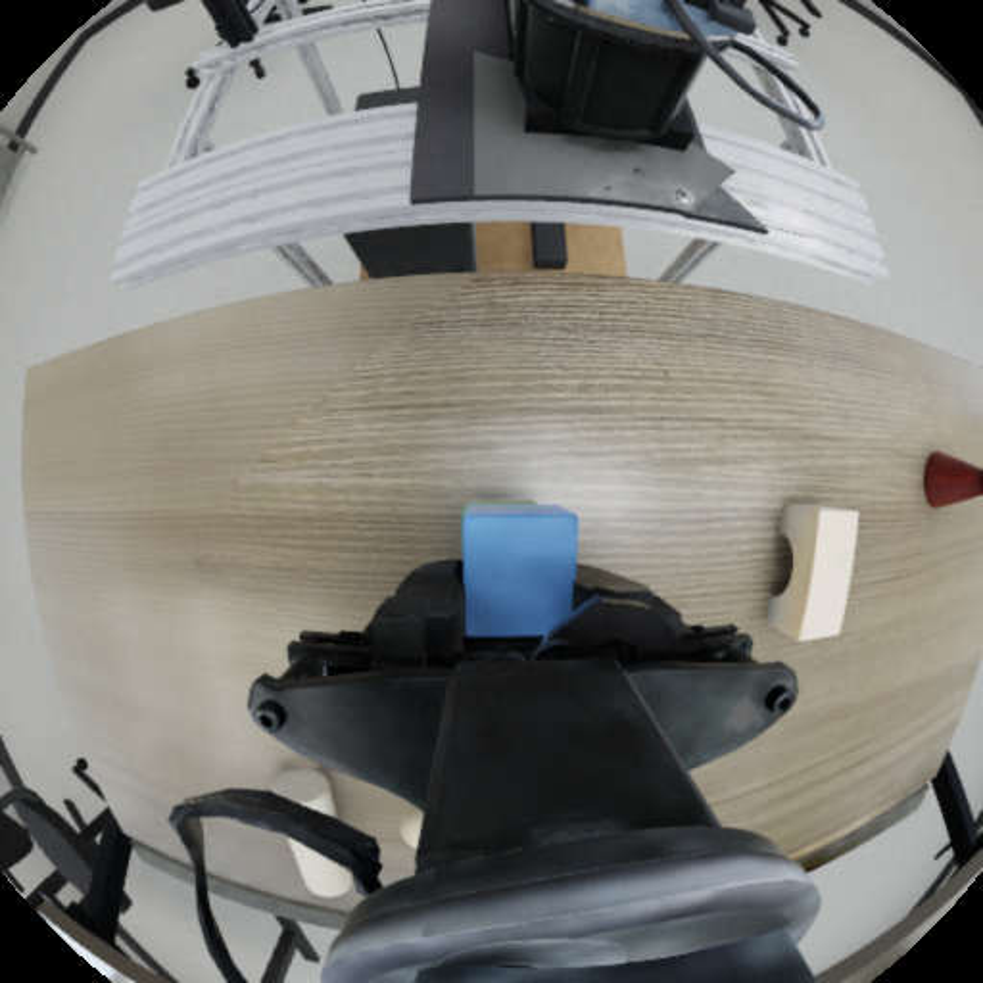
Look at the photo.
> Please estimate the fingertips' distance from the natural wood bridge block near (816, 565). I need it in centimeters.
14
